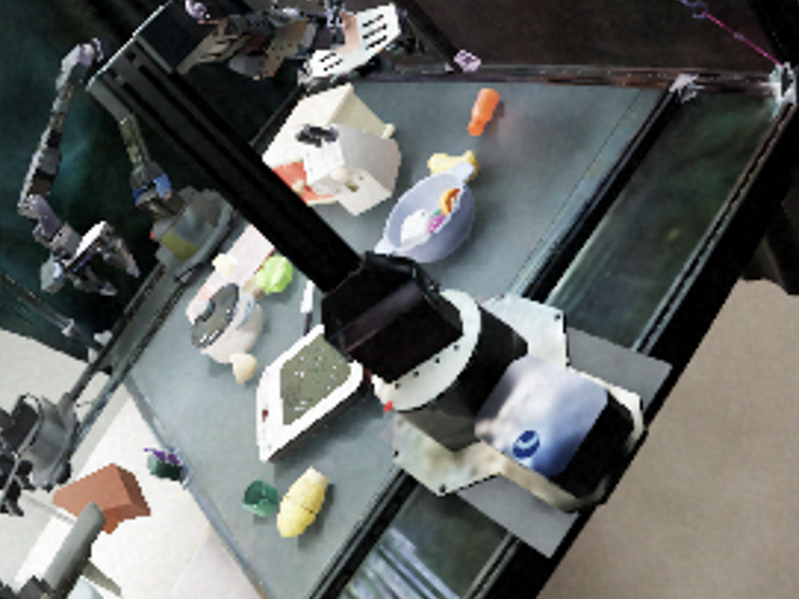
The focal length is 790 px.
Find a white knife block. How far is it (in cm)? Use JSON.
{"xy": [358, 154], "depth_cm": 108.3}
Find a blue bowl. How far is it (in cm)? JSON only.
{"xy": [461, 210], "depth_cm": 91.6}
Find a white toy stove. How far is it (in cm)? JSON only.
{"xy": [290, 420], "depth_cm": 90.0}
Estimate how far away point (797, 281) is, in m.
1.192
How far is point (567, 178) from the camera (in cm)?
90.7
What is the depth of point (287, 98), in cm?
164.4
